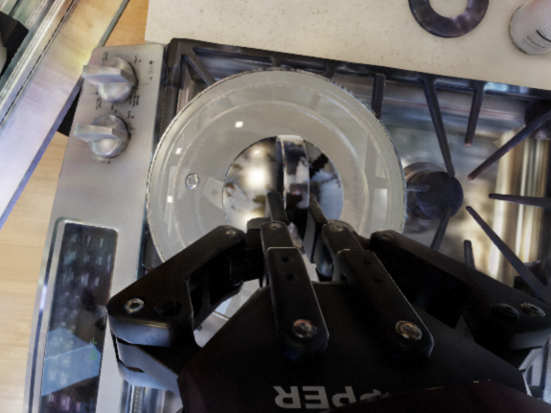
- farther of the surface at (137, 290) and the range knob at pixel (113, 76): The range knob at pixel (113, 76).
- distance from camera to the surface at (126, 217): 0.35m.
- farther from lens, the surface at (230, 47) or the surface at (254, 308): The surface at (230, 47).
